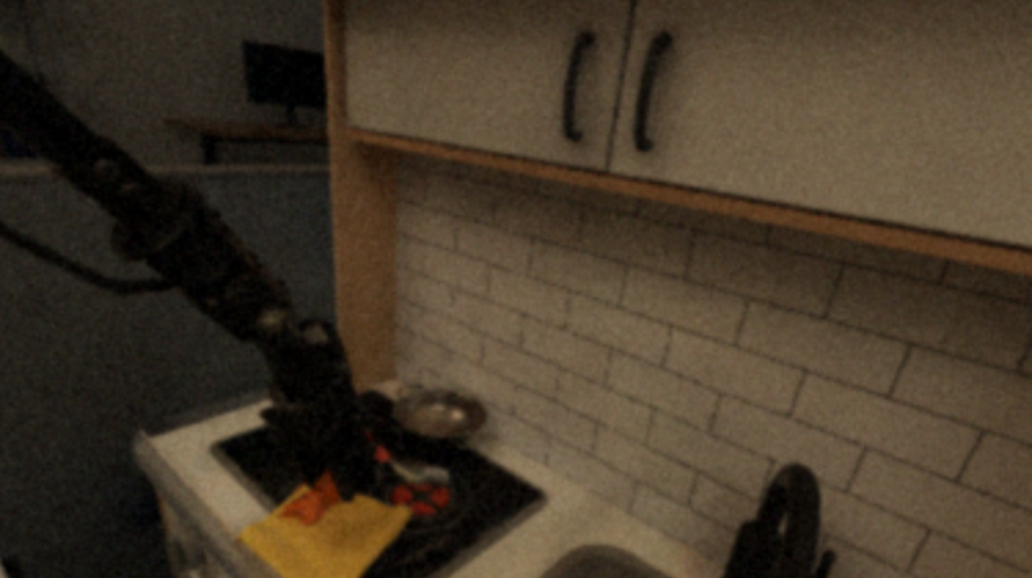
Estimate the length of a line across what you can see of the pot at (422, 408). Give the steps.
Actual span ≈ 9.8 cm
Edges: (394, 413), (486, 423)
Span in pixels = √((486 - 394)² + (423 - 413)²) = 93 px
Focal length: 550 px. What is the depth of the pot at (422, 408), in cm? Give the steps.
Distance = focal length × actual span / span in pixels = 550 × 9.8 / 93 = 58.0 cm
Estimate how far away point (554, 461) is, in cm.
55.2
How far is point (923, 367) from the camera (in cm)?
32.9
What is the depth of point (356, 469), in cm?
39.4
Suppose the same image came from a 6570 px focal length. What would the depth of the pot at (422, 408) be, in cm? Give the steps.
Distance = focal length × actual span / span in pixels = 6570 × 9.8 / 93 = 692.3 cm
